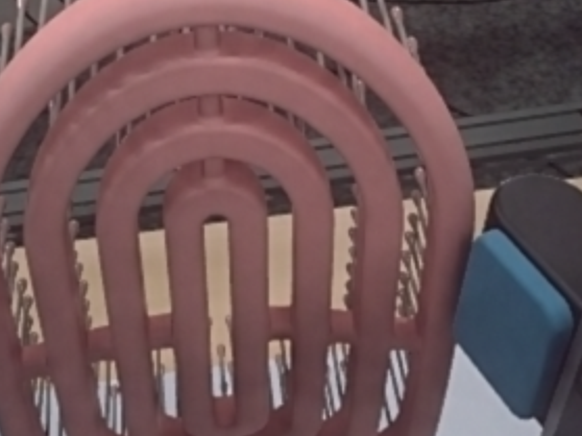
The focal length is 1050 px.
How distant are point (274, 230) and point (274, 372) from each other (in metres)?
0.10

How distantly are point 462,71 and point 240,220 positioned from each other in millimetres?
1515

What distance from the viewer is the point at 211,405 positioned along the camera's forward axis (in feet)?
0.58

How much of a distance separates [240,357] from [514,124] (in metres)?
1.37

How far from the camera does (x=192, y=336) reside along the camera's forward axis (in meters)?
0.16

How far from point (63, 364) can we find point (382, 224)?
0.173ft

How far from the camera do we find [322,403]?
178mm

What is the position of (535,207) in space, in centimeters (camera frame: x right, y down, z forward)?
(3.3, -0.1, 14.3)

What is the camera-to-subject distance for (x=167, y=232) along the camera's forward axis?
5.84 inches

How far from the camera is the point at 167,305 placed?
0.55 metres

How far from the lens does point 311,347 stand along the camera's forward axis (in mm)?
166

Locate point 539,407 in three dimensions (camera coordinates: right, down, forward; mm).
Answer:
(33, 25, 141)

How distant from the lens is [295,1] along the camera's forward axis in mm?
131

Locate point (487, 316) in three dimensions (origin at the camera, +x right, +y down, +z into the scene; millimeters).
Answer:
(27, 13, 143)

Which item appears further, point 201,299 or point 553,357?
point 201,299

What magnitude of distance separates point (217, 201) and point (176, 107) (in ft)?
0.05

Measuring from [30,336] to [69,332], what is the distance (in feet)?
0.12

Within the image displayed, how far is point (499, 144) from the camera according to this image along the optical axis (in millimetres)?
1476

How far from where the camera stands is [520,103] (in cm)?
157.5
